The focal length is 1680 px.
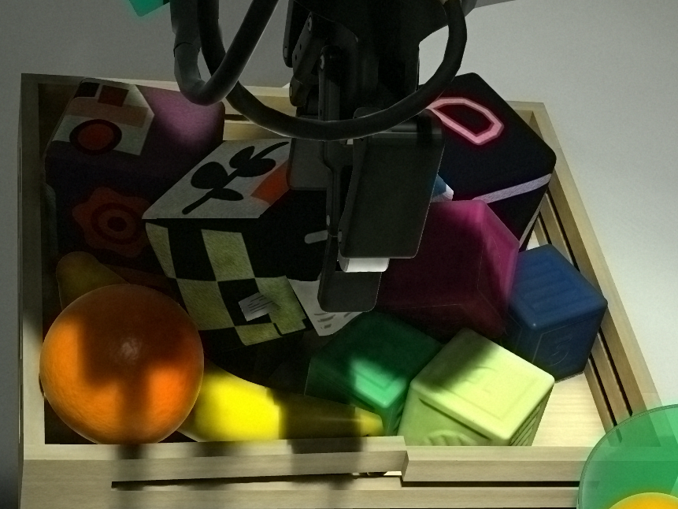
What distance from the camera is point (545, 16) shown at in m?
1.159

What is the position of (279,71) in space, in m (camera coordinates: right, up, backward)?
(-0.050, 0.153, -1.404)

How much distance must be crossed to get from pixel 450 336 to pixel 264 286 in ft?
0.385

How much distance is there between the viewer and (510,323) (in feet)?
2.757

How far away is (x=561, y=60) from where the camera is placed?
44.08 inches

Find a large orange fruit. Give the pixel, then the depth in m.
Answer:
[122,391], 0.709 m

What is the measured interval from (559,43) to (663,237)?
0.662 ft

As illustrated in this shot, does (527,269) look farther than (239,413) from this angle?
Yes

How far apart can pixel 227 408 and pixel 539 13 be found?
49.4 centimetres

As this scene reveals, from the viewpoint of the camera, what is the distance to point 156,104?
0.858 m

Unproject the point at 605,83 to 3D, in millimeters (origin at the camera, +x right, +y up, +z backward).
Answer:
(176, 113, -1107)

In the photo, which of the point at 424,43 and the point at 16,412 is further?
the point at 16,412

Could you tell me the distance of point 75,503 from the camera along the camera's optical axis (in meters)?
0.733

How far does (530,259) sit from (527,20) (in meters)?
0.331

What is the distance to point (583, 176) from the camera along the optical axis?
3.355 ft

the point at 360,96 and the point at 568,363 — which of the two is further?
the point at 568,363

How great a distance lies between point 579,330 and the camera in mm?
851

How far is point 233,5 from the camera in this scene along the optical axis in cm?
135.0
